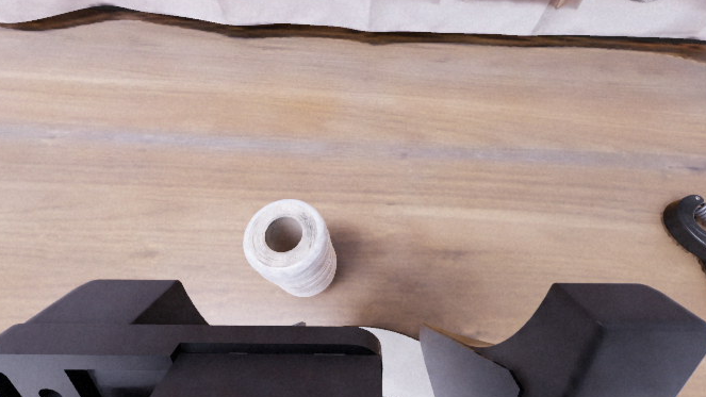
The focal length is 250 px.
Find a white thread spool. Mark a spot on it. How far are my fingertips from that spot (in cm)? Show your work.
Where the fingertips would meet: at (363, 330), depth ≈ 14.7 cm
White thread spool: at (297, 232), depth ≈ 18.0 cm
Ahead = object depth - fingertip depth = 18.0 - 14.7 = 3.3 cm
Right of the fingertips ≈ -4.6 cm
Down from the fingertips ≈ -5.1 cm
Total distance = √(ahead² + right² + down²) = √(3.3² + (-4.6)² + (-5.1)²) = 7.6 cm
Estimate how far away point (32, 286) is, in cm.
22.5
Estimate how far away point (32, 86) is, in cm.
34.2
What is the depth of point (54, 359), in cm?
3.5
